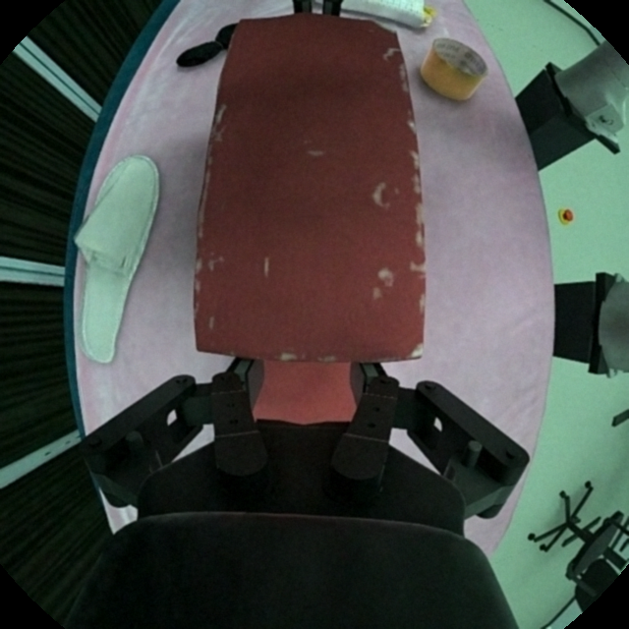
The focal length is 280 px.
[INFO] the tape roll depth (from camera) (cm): 24
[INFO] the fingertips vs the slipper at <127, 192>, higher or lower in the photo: lower
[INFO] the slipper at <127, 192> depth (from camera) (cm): 26
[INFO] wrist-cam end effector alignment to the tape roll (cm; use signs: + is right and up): (18, 32)
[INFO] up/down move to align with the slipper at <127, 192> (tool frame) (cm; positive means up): 15
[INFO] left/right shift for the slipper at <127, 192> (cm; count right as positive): -23
